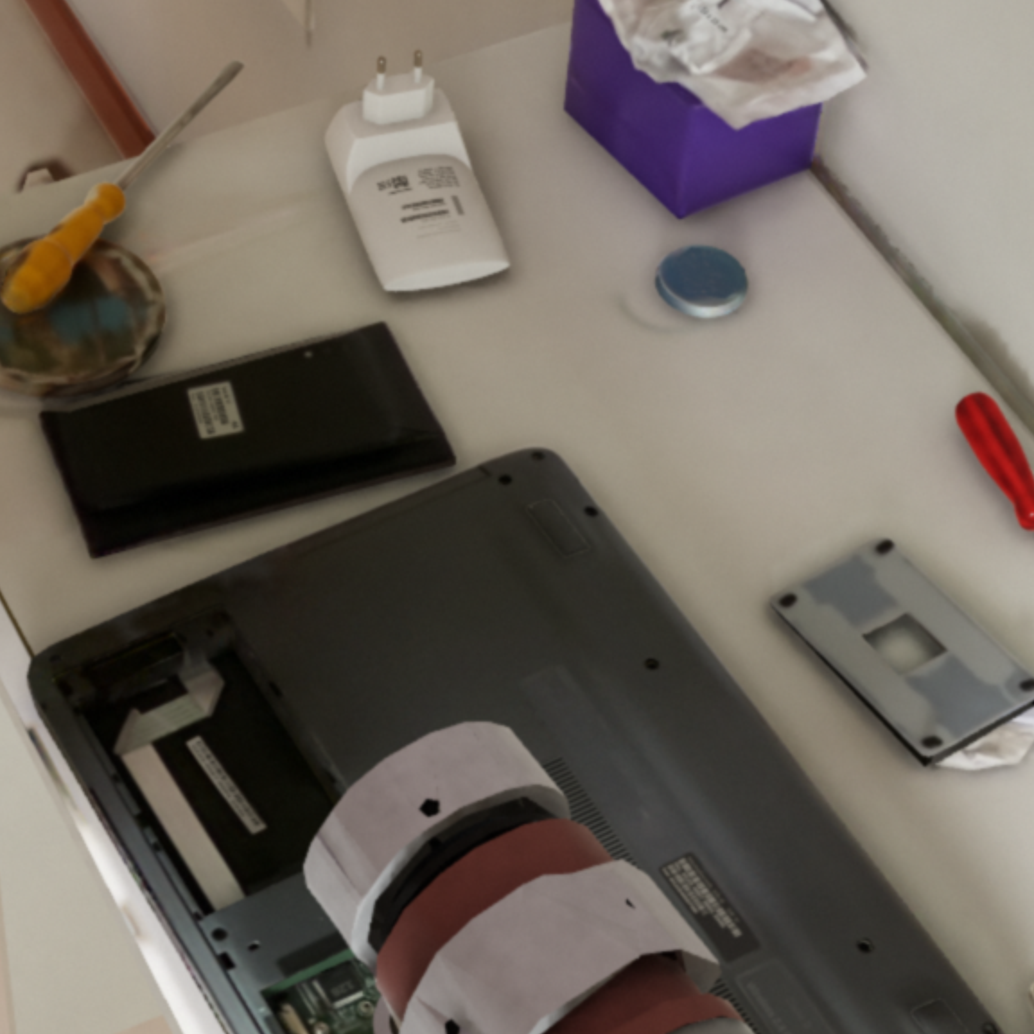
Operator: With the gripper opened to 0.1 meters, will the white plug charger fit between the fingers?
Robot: yes
